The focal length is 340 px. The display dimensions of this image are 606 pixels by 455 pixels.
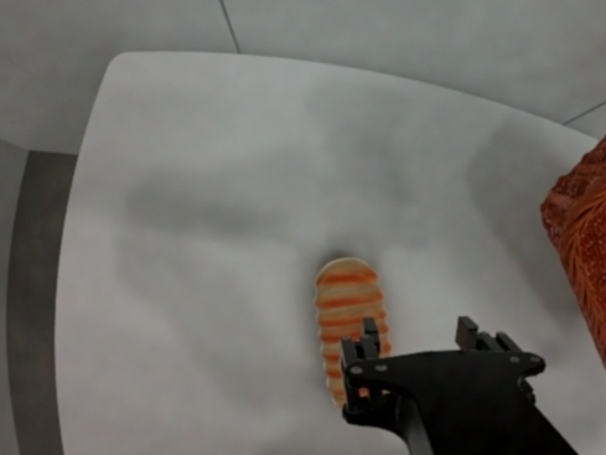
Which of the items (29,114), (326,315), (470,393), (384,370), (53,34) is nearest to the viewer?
(470,393)

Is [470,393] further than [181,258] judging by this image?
No

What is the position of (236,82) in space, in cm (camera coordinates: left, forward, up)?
(7.5, 34.4, 15.6)

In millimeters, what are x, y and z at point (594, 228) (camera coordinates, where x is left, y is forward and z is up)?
(-265, 233, -1)

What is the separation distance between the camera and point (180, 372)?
32.2 centimetres

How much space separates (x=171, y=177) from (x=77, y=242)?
0.141 metres

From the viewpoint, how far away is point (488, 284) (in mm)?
316

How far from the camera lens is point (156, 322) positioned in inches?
12.90

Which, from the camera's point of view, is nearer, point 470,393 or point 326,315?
point 470,393

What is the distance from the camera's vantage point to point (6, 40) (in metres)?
0.303

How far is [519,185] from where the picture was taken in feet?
1.058

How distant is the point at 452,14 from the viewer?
0.218m

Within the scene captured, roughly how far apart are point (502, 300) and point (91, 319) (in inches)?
17.85

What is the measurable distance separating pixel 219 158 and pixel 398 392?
0.942 feet

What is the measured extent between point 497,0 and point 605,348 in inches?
11.02

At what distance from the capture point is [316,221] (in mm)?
329

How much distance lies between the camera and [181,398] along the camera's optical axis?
1.050 ft
